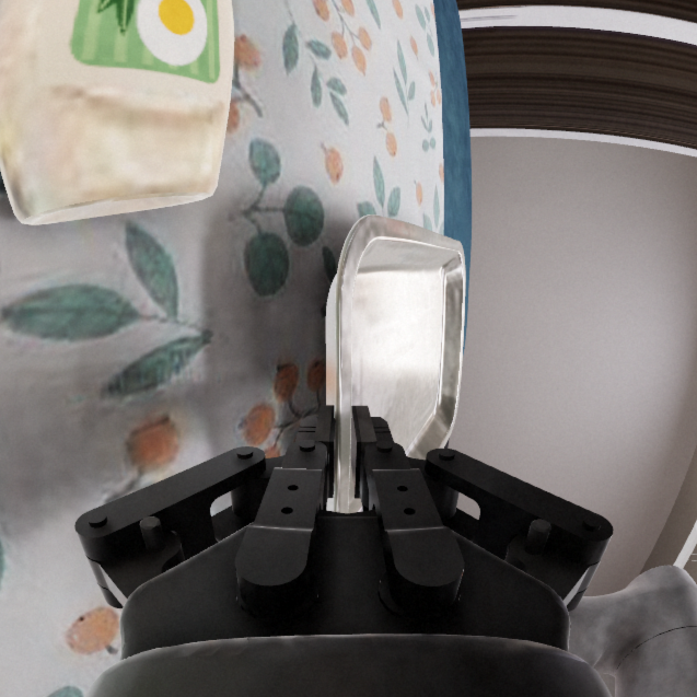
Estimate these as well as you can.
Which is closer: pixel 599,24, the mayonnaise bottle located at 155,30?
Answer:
The closer one is the mayonnaise bottle located at 155,30.
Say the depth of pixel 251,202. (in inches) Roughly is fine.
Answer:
Somewhere near 6 inches.
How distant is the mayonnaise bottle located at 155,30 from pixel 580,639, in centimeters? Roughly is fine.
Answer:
Roughly 41 centimeters in a straight line.
